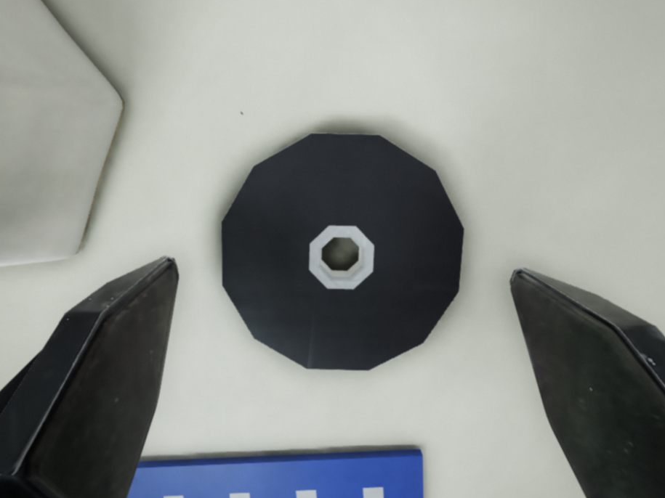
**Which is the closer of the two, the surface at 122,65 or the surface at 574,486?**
surface at 122,65

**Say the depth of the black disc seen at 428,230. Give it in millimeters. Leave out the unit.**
99

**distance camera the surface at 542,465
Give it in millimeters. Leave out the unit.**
123

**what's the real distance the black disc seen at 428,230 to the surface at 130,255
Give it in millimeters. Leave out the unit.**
81

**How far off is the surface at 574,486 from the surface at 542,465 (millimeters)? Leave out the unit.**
13

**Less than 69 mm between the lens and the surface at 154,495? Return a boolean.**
false

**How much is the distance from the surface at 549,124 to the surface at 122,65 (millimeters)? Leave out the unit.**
113

